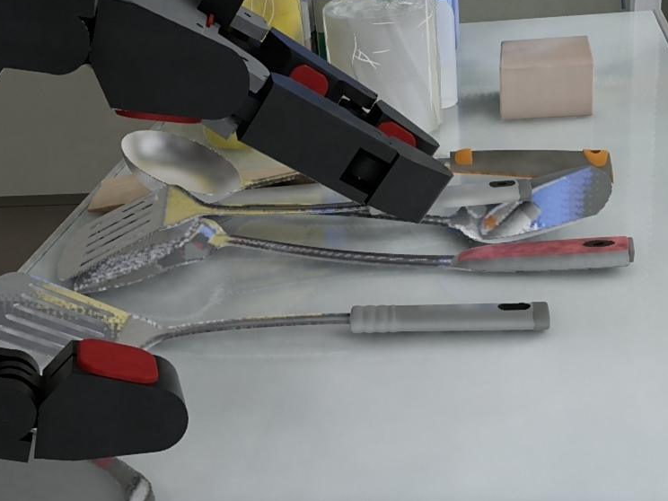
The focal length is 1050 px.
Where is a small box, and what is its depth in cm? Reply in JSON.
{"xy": [560, 75], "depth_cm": 87.4}
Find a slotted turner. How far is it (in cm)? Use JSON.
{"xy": [168, 215], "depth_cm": 70.1}
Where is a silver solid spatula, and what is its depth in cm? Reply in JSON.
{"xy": [38, 499], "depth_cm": 47.2}
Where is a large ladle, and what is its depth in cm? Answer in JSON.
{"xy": [160, 154], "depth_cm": 82.3}
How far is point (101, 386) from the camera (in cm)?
37.6
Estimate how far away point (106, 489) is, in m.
0.485
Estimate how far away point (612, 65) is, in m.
1.009
